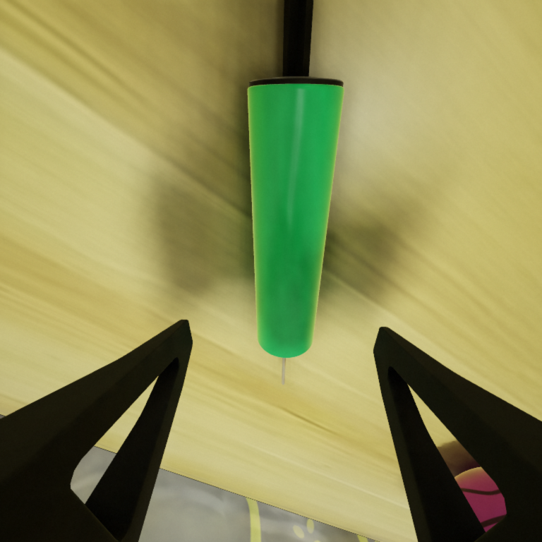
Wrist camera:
**Question:** Camera-wise, the spot at pixel (68, 244) or the green hand pump at (278, 149), which is closer? Tell me briefly.
**Answer:** Looks like the green hand pump at (278, 149).

**Question:** Let me check the distance from the green hand pump at (278, 149) to the spot at pixel (410, 502). In cm, please. Tell me briefly.
**Answer:** approx 11.4 cm

**Question:** Let me know the depth of the spot at pixel (410, 502). In cm, please. Tell me briefly.
**Answer:** Maybe 8.0 cm.

**Question:** I want to know how far the spot at pixel (90, 189) is from the camera. In cm, please. Tell me briefly.
**Answer:** The camera is 11.8 cm from the spot at pixel (90, 189).

**Question:** Find the depth of the spot at pixel (81, 171). In cm, please. Tell me briefly.
**Answer:** I'd estimate 11.4 cm.

**Question:** Depth reading at the spot at pixel (468, 223)? In cm, please. Tell me briefly.
**Answer:** Roughly 11.9 cm from the viewpoint.

**Question:** In this picture, how far from the camera is the spot at pixel (226, 281)? In cm, please. Tell me briefly.
**Answer:** 14.1 cm, roughly.

